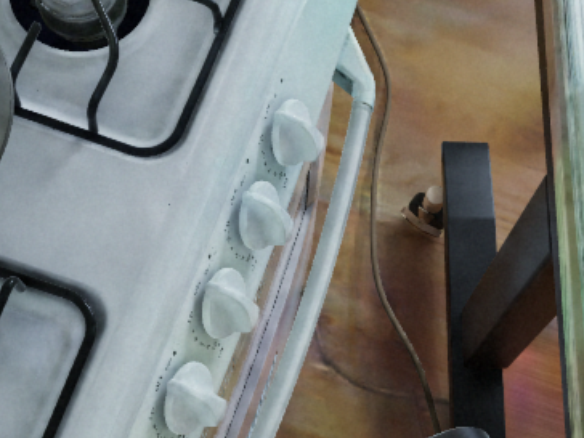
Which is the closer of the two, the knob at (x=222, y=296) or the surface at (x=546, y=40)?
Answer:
the knob at (x=222, y=296)
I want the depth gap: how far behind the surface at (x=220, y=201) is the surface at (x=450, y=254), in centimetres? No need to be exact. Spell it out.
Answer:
eighty centimetres
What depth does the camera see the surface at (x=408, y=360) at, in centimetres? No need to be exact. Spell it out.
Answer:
one hundred seventy-one centimetres
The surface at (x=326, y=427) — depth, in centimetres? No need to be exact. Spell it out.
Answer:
one hundred sixty-seven centimetres
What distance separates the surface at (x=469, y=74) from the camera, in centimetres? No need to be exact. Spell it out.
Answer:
one hundred eighty-six centimetres
